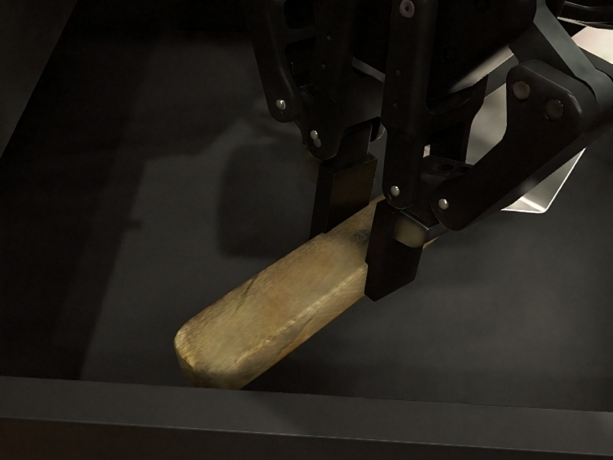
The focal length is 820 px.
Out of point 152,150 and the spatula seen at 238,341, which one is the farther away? point 152,150
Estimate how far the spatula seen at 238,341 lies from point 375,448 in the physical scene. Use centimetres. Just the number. 6.5
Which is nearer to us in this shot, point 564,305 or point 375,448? point 375,448
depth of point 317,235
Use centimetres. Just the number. 28.5
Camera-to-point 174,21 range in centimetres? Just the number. 44.2
